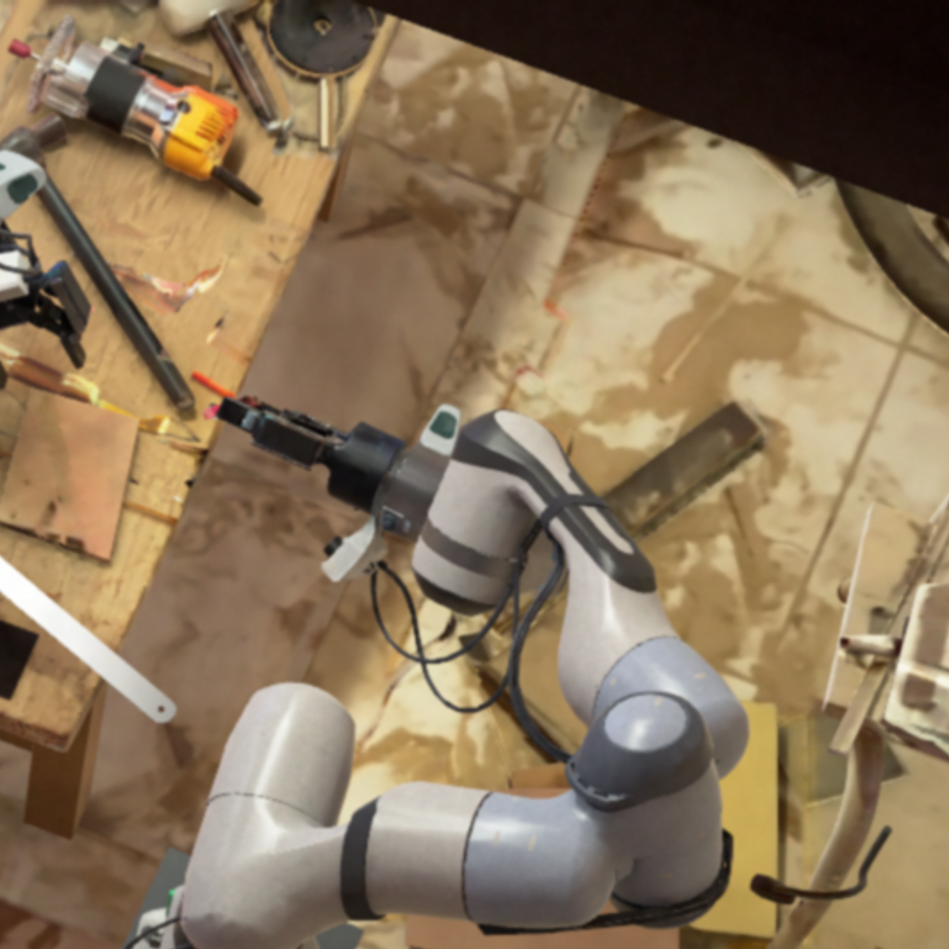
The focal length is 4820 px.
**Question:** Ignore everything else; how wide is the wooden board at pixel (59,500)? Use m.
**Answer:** 0.11 m.

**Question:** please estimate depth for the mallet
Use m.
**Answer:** 4.71 m.

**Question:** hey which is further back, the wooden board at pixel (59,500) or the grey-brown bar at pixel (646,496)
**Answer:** The grey-brown bar.

